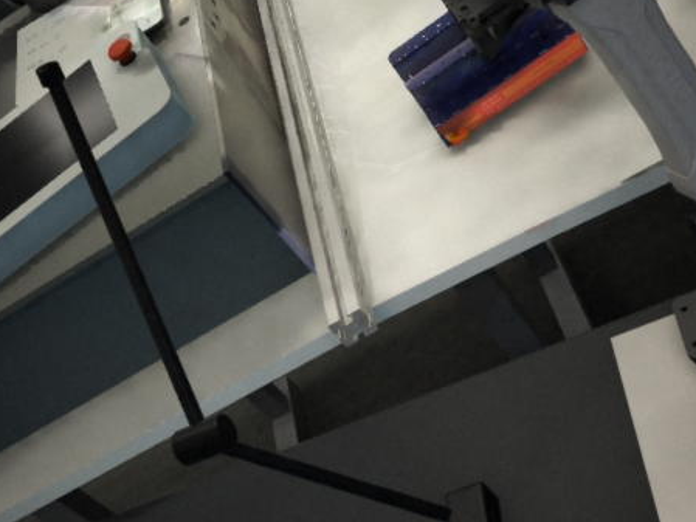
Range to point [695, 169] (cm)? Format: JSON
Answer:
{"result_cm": 88}
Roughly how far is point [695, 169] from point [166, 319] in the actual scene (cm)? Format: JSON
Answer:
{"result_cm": 64}
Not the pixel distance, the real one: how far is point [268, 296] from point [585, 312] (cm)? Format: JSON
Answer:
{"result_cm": 100}
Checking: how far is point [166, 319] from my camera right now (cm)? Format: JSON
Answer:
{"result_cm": 129}
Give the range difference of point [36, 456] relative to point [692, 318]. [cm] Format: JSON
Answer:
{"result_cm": 35}
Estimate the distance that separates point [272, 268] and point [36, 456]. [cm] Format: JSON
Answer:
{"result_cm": 38}
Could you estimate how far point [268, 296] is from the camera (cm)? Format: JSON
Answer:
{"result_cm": 130}
